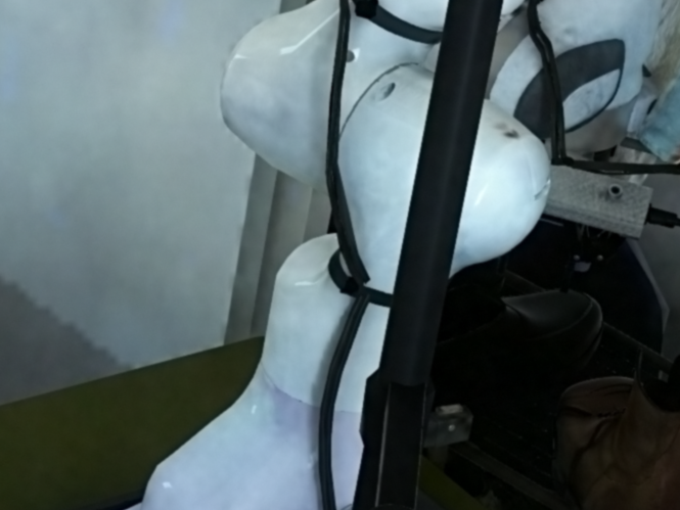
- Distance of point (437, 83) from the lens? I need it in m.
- 2.33 meters
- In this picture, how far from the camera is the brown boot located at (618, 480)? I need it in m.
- 3.44 meters
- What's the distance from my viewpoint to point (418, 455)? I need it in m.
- 2.35 meters
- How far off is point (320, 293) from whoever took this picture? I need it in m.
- 2.80 meters
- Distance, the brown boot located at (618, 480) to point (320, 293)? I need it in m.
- 0.71 meters
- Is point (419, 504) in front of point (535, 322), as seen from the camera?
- yes
